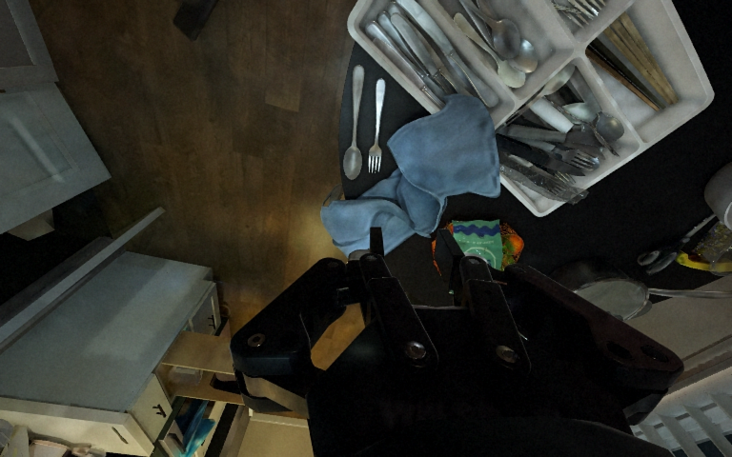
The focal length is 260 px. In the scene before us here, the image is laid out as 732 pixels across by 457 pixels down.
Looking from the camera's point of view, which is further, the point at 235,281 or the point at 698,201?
the point at 235,281

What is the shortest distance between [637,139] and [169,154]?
169.5cm

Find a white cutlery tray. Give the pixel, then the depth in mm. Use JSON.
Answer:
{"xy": [676, 51], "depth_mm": 376}

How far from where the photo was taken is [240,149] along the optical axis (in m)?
1.270

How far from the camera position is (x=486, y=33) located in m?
0.387

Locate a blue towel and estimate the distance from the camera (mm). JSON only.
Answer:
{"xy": [440, 145], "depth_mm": 437}

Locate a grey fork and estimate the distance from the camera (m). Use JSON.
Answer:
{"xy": [538, 144], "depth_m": 0.459}

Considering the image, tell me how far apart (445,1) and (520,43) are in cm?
13.2

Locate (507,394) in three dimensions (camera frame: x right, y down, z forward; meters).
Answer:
(0.037, 0.044, 0.068)

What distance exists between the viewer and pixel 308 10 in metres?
0.954

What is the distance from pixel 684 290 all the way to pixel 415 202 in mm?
653

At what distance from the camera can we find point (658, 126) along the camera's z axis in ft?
1.432

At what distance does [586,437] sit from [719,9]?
0.672m

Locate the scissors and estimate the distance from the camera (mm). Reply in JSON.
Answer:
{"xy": [656, 265], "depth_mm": 634}

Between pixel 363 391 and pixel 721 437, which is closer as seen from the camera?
pixel 363 391

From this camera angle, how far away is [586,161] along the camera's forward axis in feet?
1.594

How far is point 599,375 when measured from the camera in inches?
3.12

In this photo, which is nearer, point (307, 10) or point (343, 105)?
point (343, 105)

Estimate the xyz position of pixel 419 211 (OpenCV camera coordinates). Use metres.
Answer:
(0.108, -0.033, 0.520)

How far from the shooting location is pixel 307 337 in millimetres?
81

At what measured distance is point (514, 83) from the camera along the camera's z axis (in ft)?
1.380

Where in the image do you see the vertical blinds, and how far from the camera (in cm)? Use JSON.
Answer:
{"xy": [702, 421], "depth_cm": 74.1}
